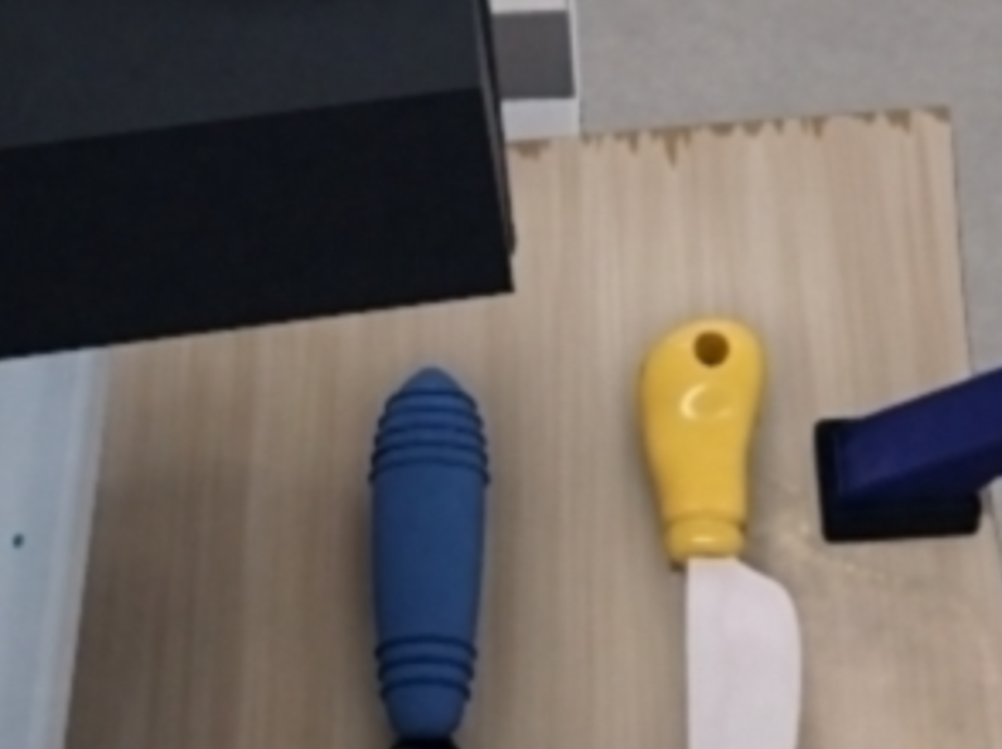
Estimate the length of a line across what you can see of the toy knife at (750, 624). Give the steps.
Actual size ≈ 2.2 cm
Endpoints: (685, 631), (797, 620)
Size in the image = √((797 - 685)² + (631 - 620)²) = 113 px
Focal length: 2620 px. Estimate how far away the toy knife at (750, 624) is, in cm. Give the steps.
Depth = focal length · actual size / size in the image = 2620 · 2.2 / 113 = 51.0 cm
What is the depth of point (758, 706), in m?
0.509
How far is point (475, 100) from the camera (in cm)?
23.5
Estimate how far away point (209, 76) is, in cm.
23.8
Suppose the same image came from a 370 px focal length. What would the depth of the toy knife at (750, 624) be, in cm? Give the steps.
Depth = focal length · actual size / size in the image = 370 · 2.2 / 113 = 7.2 cm
